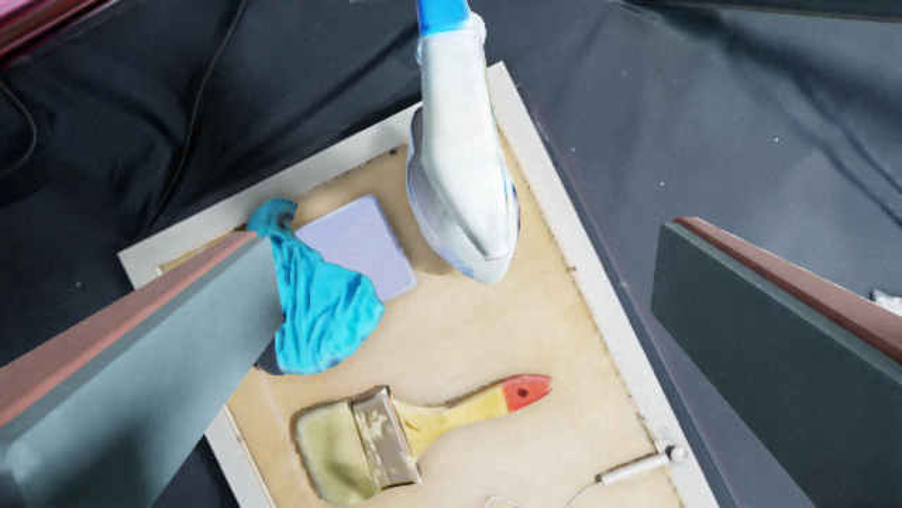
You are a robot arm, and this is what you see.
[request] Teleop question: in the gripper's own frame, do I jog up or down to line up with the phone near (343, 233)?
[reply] down
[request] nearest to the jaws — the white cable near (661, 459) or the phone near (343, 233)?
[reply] the phone
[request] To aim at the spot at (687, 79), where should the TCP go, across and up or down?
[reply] 0.175 m right, then 0.039 m up
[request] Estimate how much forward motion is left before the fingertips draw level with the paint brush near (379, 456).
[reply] 0.151 m
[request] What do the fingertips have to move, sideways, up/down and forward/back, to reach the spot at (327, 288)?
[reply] 0.085 m left, then 0.089 m down, then 0.181 m forward
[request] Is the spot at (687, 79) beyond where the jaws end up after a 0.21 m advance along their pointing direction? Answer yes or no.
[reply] yes
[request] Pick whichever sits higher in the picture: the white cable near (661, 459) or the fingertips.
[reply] the fingertips
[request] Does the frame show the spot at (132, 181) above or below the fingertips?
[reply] above
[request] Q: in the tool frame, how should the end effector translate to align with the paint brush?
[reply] 0.052 m left, then 0.198 m down
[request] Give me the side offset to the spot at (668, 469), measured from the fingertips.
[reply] 0.145 m right
